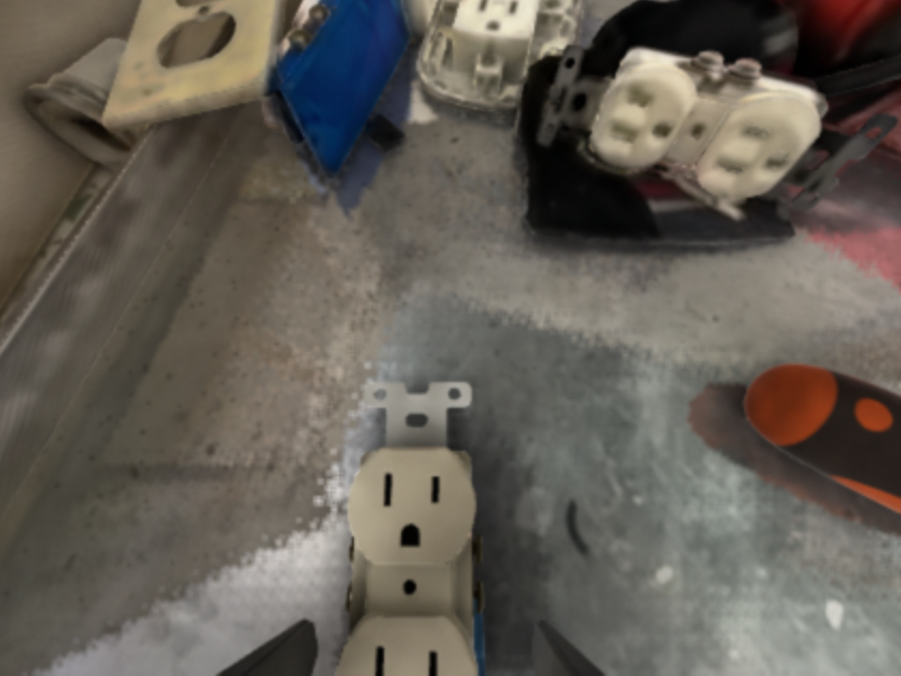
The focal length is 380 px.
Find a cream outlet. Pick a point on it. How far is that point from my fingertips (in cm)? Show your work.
Where the fingertips would meet: at (424, 632), depth ≈ 9.3 cm
Cream outlet: at (687, 95), depth ≈ 12.5 cm
Forward = object depth − fingertip depth = 12.5 − 9.3 = 3.2 cm
Right of the fingertips ≈ 8.4 cm
Down from the fingertips ≈ -15.2 cm
Total distance = √(forward² + right² + down²) = √(3.2² + 8.4² + (-15.2)²) = 17.7 cm
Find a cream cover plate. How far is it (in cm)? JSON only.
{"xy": [140, 84], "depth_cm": 14.8}
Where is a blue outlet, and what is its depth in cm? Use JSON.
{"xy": [335, 52], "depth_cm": 14.2}
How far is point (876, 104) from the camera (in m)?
0.138
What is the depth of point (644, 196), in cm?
15.2
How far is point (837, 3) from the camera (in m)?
0.128
